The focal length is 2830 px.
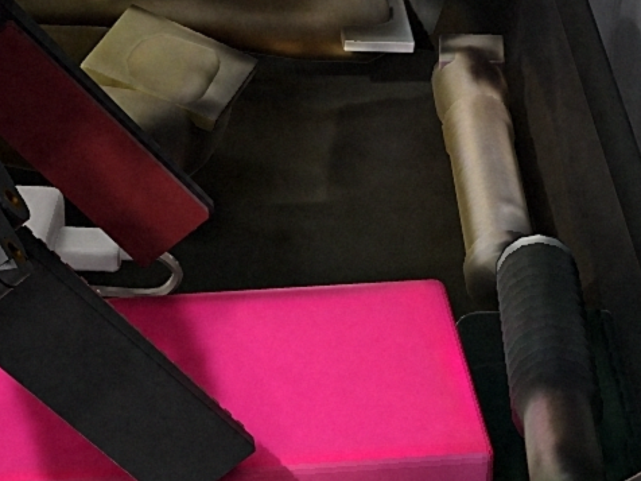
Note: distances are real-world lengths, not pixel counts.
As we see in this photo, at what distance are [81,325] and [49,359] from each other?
0.010m

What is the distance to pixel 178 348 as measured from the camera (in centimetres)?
64.7

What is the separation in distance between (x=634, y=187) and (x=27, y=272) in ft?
0.848

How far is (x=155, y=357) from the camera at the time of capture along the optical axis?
57.2 cm

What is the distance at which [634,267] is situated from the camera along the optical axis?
722 mm

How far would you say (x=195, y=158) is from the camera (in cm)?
82.8

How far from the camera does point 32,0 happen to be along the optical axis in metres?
0.891

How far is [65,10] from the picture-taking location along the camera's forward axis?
89.1cm

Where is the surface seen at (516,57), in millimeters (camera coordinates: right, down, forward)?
(62, -58, 904)

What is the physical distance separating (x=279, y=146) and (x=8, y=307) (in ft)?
1.077

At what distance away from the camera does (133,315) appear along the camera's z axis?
0.658m

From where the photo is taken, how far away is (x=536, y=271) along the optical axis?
72.8 cm

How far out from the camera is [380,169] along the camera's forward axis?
0.866m

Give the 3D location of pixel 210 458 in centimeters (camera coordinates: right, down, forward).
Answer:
(-2.3, 4.5, 58.6)

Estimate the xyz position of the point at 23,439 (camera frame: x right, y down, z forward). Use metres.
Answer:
(-0.065, 0.043, 0.615)
